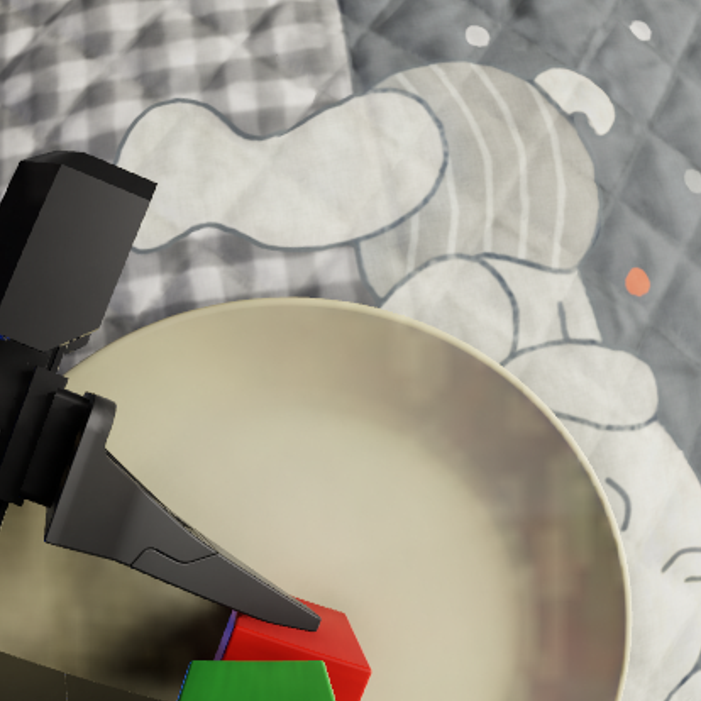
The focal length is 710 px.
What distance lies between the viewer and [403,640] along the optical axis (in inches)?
8.01

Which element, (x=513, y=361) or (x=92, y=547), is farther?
(x=513, y=361)

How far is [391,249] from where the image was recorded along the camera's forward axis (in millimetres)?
225

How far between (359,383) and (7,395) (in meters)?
0.10

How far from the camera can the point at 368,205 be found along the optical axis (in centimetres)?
22.6

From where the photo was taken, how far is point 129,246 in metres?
0.12

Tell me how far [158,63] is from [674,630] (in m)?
0.26

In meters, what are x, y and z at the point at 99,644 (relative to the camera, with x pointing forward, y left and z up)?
(0.193, 0.073, -0.089)

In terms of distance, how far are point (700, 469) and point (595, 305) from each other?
0.07 m

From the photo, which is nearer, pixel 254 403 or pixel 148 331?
pixel 148 331

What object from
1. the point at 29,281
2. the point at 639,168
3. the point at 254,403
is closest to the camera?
the point at 29,281

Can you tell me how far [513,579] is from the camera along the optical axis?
207 millimetres

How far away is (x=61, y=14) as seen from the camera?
0.729 feet

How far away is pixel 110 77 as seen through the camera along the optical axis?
0.22m

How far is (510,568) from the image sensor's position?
0.21 meters

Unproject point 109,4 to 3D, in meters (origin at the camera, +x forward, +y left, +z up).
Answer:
(0.223, 0.084, 0.124)

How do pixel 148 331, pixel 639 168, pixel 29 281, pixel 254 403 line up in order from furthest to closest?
pixel 639 168
pixel 254 403
pixel 148 331
pixel 29 281

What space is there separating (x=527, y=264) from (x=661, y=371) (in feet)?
0.19

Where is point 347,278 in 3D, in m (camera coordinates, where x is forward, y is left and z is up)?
(0.221, 0.001, 0.022)

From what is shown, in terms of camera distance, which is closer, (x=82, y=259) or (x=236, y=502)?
(x=82, y=259)

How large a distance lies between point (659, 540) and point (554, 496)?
5.1cm

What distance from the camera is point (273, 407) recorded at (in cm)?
20.7

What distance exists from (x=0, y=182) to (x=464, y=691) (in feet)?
0.73
